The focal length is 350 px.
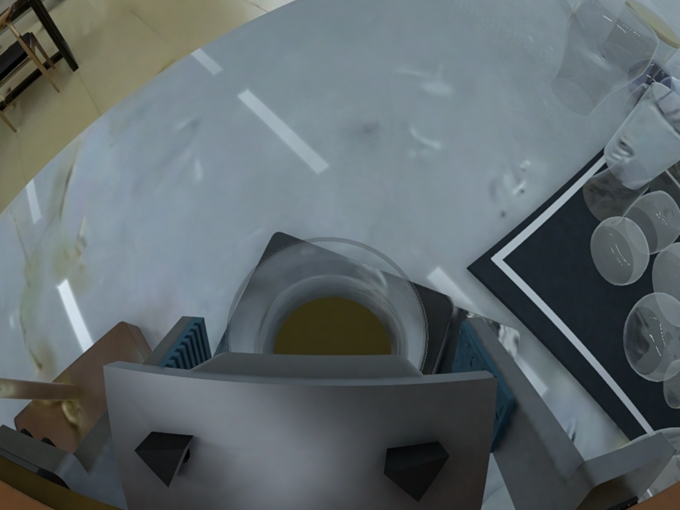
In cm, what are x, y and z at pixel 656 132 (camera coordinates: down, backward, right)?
(-10.7, -20.3, 27.7)

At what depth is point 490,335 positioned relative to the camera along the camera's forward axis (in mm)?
102

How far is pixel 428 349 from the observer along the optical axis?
202mm

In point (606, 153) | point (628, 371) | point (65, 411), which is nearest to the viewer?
point (65, 411)

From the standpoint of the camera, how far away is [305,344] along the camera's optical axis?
19.0 centimetres

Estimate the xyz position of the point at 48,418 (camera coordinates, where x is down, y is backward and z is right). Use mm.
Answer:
(127, -182, -226)

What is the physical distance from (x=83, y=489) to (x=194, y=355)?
6.2 centimetres

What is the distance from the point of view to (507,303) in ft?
0.762

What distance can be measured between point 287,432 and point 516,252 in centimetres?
26.7

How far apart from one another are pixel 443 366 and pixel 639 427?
7.87 inches

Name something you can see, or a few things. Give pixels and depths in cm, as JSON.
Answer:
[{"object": "carafe", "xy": [594, 69], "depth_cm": 24.4}, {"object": "glass", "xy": [627, 241], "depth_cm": 22.0}, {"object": "clear cup", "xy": [608, 202], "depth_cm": 24.0}]

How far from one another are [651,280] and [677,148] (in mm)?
125

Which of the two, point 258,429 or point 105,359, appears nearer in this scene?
point 258,429

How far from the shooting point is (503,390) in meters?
0.078

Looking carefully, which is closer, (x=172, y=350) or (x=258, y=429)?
(x=258, y=429)

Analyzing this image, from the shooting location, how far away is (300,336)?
19.2 cm

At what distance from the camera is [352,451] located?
20mm

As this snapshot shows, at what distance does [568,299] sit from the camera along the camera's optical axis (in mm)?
232
